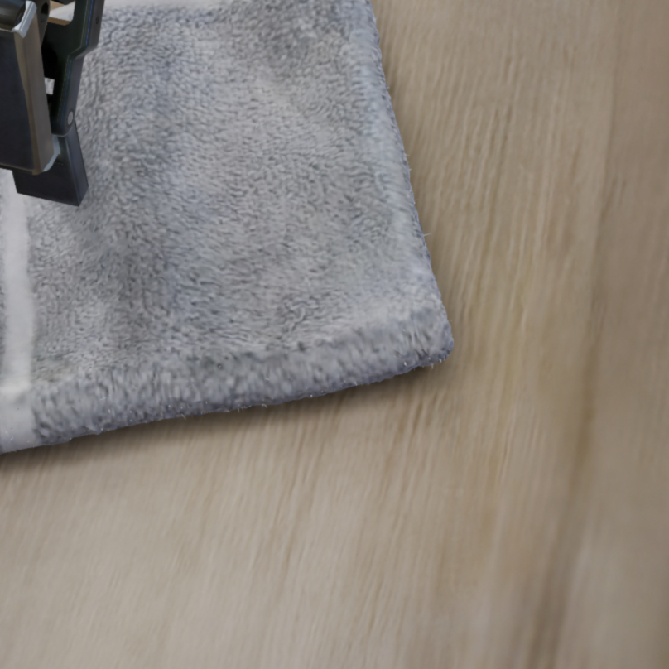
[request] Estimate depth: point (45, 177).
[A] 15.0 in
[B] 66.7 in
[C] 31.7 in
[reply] C
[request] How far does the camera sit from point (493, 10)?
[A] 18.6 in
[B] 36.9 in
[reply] B
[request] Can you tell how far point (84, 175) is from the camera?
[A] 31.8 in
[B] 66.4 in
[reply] A
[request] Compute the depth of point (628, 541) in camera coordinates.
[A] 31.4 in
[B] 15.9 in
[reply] A
